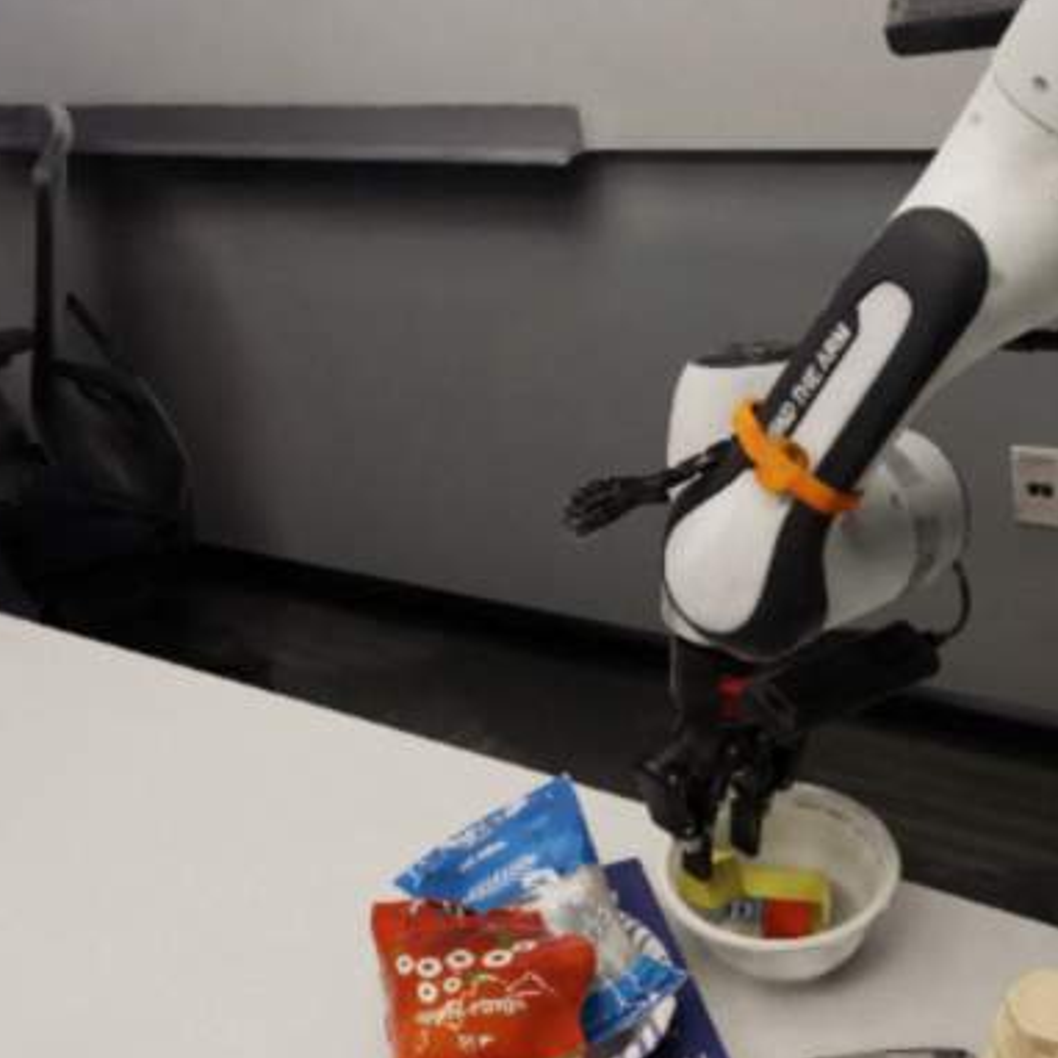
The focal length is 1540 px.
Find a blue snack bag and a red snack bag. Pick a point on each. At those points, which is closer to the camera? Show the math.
Blue snack bag: at (555, 840), depth ≈ 98.2 cm
Red snack bag: at (463, 976), depth ≈ 88.5 cm
Comparison: 88.5 < 98.2
Closer: red snack bag
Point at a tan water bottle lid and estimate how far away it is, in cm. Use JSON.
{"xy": [1051, 1042], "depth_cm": 62.0}
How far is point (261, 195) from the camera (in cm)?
261.6
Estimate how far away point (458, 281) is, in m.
2.458
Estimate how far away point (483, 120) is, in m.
2.219
